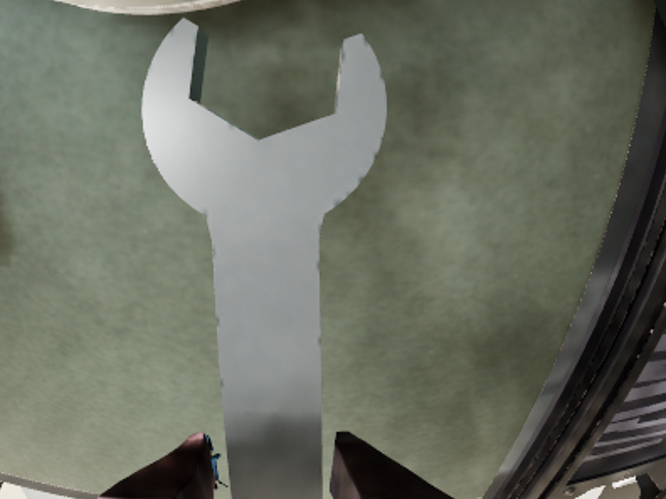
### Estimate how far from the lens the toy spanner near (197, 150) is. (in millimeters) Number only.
81

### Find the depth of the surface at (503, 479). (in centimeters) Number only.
23.8

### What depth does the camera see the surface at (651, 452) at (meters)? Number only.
0.257

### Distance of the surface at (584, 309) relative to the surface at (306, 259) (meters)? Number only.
0.135

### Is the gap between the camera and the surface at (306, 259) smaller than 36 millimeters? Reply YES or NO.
NO.

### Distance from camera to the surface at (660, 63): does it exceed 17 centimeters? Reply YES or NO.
NO.

